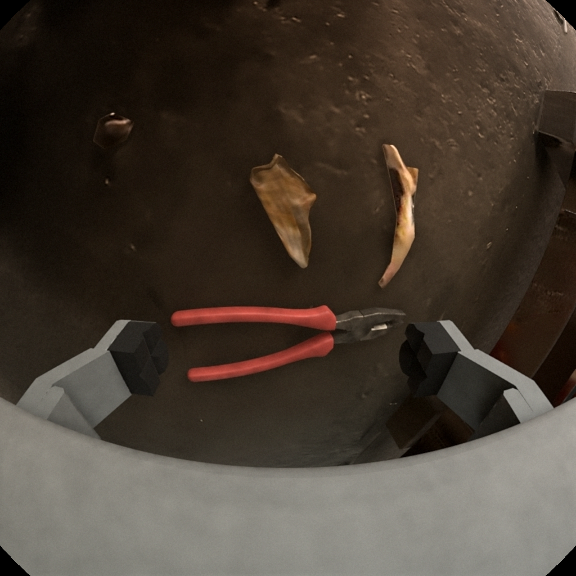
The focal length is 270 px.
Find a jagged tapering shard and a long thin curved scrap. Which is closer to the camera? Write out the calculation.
Jagged tapering shard: pixel (294, 194), depth: about 17.3 cm
Long thin curved scrap: pixel (404, 203), depth: about 19.5 cm
Depths: 17.3 < 19.5
Answer: jagged tapering shard
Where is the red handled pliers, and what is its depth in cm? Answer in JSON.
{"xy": [354, 324], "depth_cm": 23.2}
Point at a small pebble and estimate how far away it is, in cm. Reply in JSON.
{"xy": [116, 132], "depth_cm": 12.6}
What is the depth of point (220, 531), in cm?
2.0
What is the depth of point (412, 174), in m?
0.184
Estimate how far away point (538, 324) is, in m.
0.205
